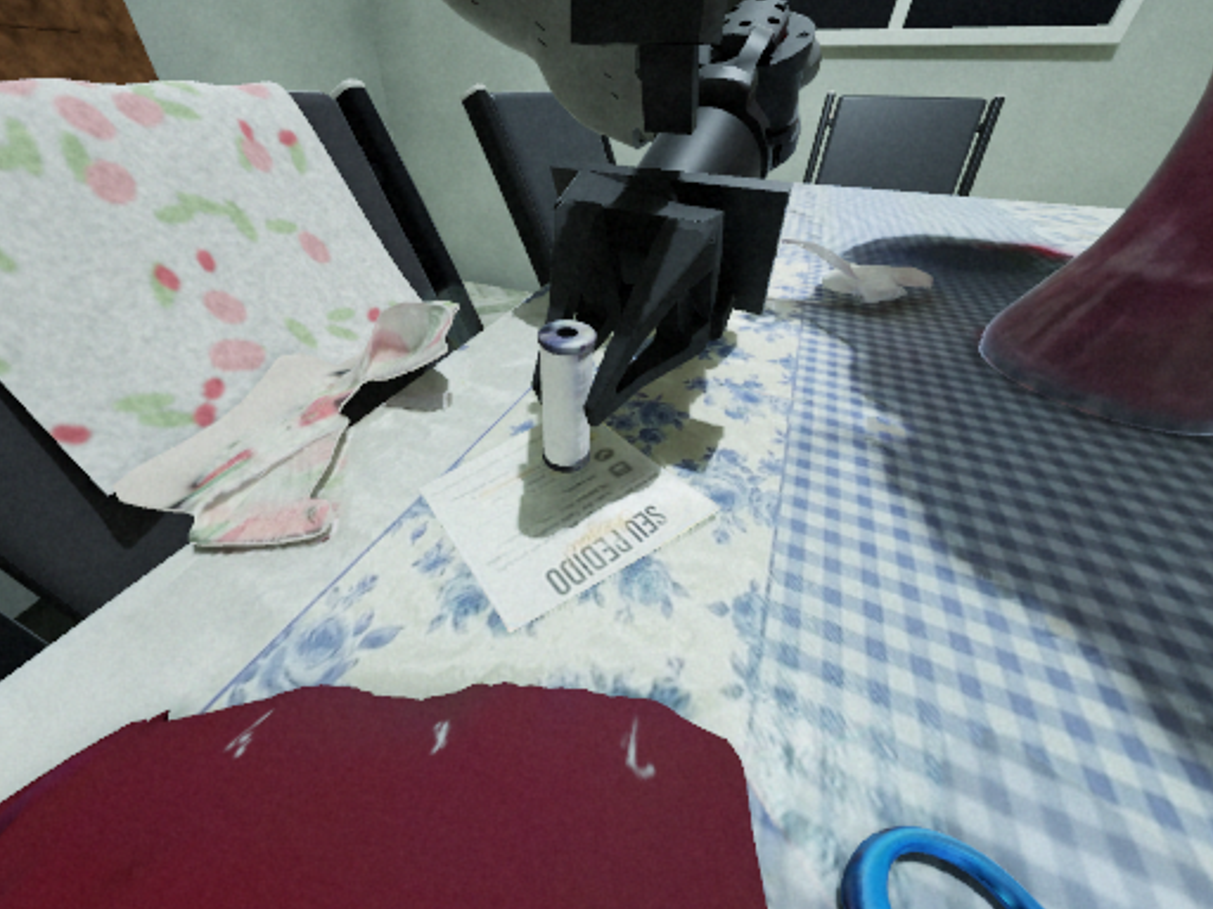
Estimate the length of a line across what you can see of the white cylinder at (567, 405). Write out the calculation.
Actual size ≈ 6.2 cm
Edge pixels: (567, 320), (567, 472)
Size in pixels = 472 - 320 = 152 px
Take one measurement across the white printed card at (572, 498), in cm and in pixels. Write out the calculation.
Actual size ≈ 10.1 cm
Edge pixels: (464, 561), (646, 456)
Size in pixels = √((646 - 464)² + (561 - 456)²) = 210 px
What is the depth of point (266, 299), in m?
0.273
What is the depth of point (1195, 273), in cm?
23.4
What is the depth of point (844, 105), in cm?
108.1
